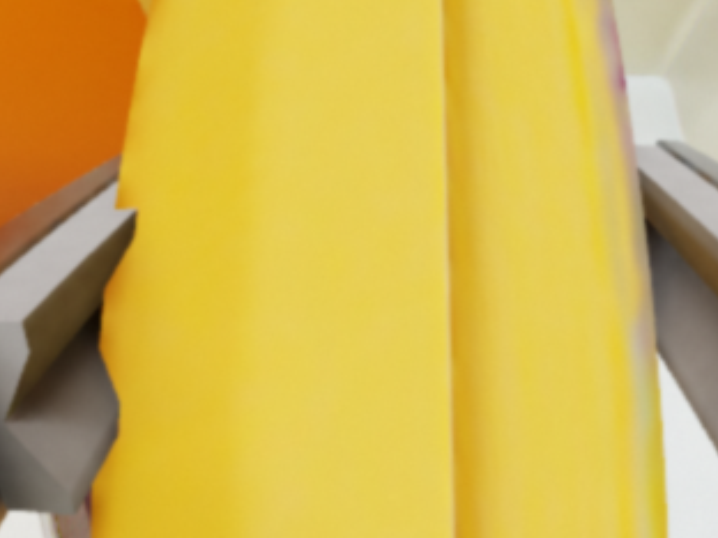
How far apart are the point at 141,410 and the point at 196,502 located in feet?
0.037

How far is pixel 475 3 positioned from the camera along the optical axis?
104 mm

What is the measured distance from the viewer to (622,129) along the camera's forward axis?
0.316ft

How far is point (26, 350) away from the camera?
0.056 m

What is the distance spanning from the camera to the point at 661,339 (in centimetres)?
8.5

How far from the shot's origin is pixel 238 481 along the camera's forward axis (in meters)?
0.072

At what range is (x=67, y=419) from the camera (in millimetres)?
67

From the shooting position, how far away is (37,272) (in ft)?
0.213

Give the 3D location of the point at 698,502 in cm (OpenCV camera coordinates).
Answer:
(14.5, 10.0, 28.9)

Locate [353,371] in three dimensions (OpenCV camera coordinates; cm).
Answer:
(-0.1, 1.0, 7.5)

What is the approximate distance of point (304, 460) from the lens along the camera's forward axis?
0.072 metres

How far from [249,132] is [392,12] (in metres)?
0.023

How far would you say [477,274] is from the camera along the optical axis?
9.1cm

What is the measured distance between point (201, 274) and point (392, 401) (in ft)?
0.080

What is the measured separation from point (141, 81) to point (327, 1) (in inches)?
0.97

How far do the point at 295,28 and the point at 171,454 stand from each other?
0.051 metres

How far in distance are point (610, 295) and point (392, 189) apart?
3.1 cm

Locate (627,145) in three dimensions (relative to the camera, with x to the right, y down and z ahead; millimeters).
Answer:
(36, -17, 95)
